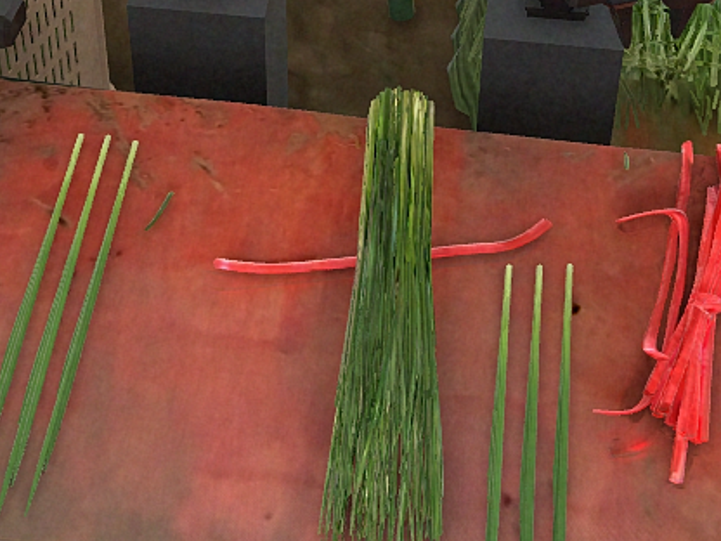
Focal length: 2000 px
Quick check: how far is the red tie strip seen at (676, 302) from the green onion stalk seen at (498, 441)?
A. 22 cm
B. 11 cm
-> A
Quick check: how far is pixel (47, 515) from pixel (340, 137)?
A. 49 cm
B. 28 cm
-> A
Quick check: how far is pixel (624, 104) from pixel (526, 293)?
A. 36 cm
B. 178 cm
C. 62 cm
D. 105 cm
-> C
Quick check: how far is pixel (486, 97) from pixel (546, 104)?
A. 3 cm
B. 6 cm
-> B
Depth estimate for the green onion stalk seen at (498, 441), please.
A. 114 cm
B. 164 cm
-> B
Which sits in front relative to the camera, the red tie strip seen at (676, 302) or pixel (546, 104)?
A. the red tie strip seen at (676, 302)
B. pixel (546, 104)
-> A
